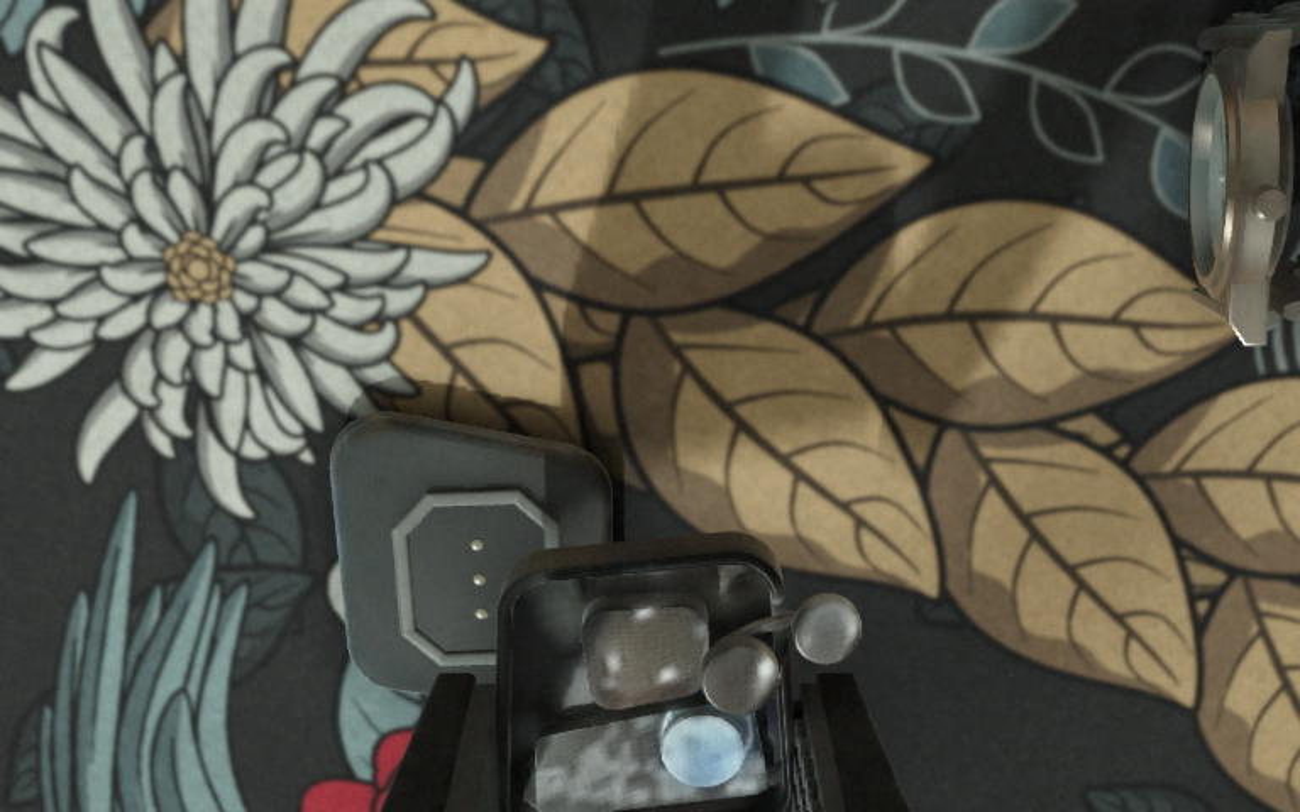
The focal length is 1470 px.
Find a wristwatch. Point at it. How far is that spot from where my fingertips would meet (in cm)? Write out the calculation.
Where the fingertips would meet: pixel (645, 757), depth ~ 17.5 cm
Wristwatch: pixel (1246, 215), depth ~ 16.4 cm
Forward = object depth - fingertip depth = 16.4 - 17.5 = -1.1 cm
Right of the fingertips ~ 6.7 cm
Down from the fingertips ~ -6.3 cm
Straight-line distance = sqrt(forward**2 + right**2 + down**2) = sqrt((-1.1)**2 + 6.7**2 + (-6.3)**2) = 9.3 cm
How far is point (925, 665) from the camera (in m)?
0.21
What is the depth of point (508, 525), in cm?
20.0
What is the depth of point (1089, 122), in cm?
19.1
